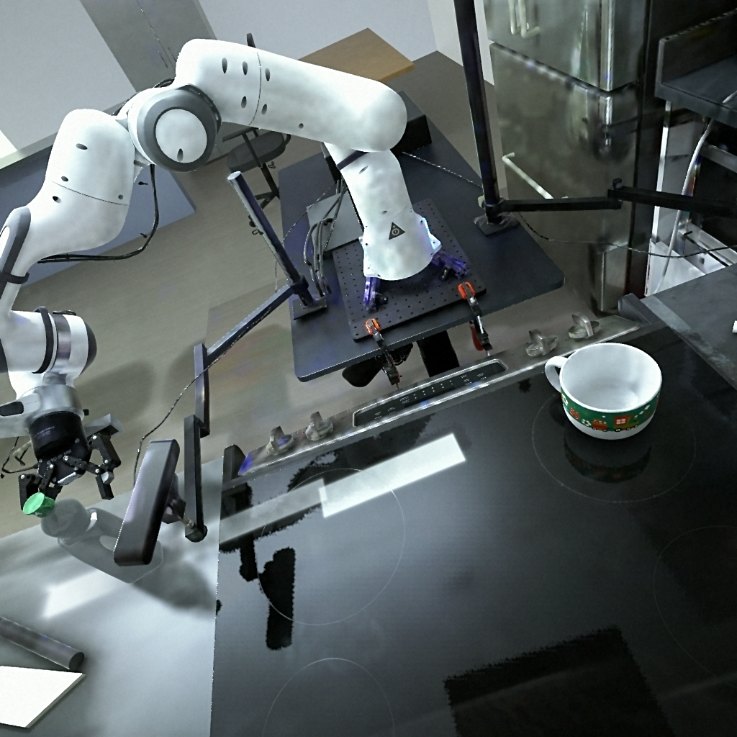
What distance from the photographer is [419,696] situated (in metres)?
0.538

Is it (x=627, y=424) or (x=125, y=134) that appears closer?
(x=627, y=424)

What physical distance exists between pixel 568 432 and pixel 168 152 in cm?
69.2

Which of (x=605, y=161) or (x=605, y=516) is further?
(x=605, y=161)

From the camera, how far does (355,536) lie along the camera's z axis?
0.695 meters

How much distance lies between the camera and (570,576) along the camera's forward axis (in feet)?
1.869

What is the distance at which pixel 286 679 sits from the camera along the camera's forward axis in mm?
596

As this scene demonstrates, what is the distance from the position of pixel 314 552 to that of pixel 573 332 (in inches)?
21.92

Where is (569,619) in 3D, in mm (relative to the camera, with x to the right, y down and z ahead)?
(229, 285, 541)

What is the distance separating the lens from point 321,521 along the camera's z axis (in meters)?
0.730

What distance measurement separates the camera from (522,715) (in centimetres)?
49.7

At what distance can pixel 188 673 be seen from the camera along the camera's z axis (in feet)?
2.123

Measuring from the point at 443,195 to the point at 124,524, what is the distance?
44.84 inches

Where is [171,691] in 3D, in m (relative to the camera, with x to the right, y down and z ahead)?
(-0.264, 0.433, 0.638)

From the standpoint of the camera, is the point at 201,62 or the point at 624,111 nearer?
the point at 201,62

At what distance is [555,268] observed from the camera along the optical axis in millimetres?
995

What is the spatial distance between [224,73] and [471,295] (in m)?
0.571
